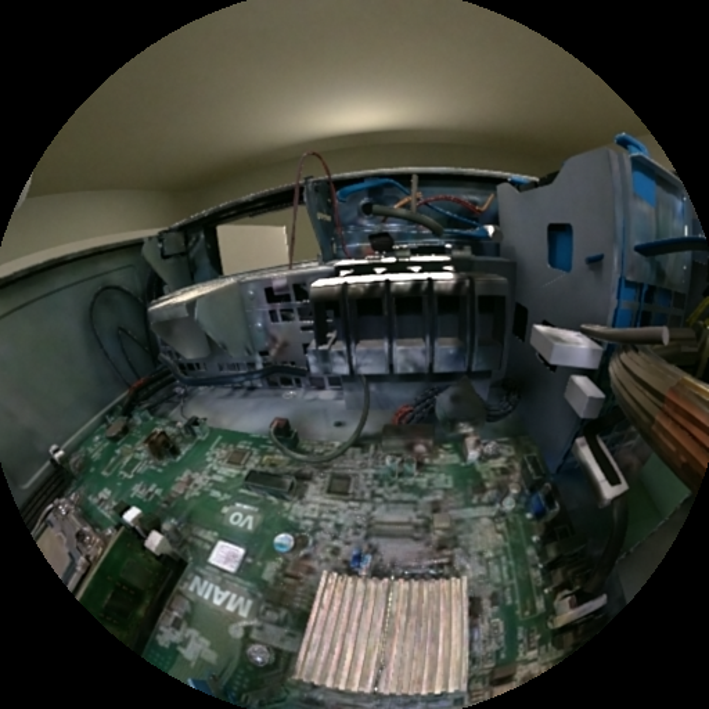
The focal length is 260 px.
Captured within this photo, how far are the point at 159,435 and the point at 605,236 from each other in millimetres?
234

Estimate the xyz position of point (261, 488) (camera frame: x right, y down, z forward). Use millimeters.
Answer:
(-40, 58, 95)

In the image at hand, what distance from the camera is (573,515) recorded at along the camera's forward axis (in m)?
0.067

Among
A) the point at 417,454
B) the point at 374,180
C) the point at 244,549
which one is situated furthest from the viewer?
the point at 374,180

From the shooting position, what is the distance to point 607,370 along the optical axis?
6.7 centimetres

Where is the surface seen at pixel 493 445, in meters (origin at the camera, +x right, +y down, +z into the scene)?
(0.068, 0.045, 0.107)

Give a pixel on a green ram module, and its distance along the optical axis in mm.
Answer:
(146, 554), 46 mm

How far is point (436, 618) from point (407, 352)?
0.368ft

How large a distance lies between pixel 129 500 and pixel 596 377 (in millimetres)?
228

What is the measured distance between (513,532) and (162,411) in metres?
0.255

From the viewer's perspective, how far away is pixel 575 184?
2.28 inches

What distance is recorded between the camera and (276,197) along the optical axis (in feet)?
0.578

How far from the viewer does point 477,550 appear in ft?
0.211

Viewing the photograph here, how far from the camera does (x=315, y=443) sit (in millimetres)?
128

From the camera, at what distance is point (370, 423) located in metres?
0.153

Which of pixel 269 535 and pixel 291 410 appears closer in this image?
pixel 269 535

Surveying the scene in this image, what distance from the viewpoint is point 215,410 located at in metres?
0.177
